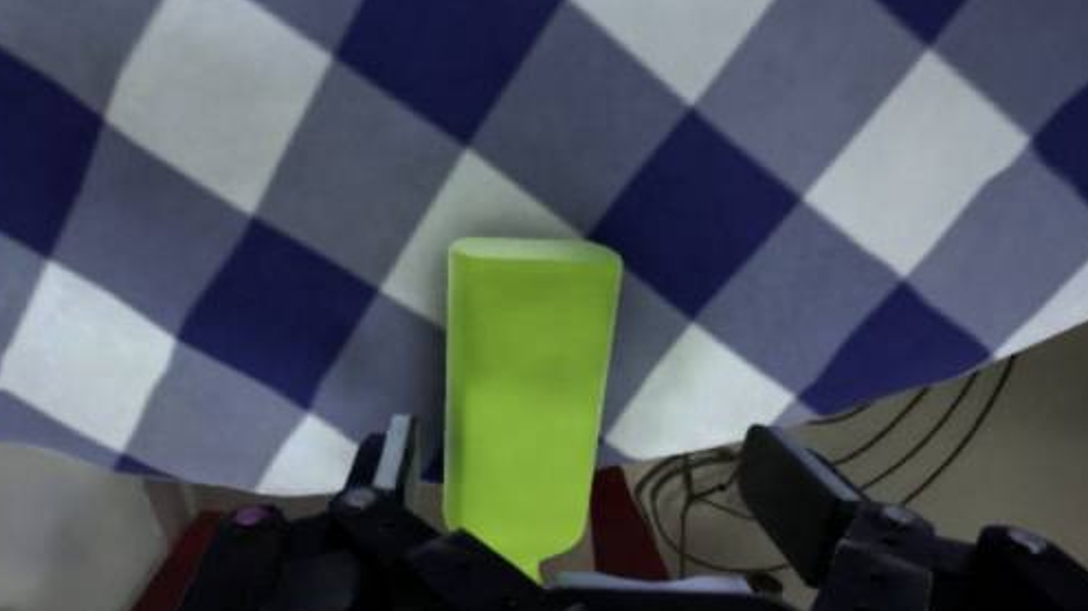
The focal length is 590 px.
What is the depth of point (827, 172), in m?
0.157
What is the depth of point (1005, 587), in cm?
10.1
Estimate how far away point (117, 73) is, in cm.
14.5
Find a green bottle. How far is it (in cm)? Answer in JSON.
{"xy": [522, 363], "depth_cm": 14.2}
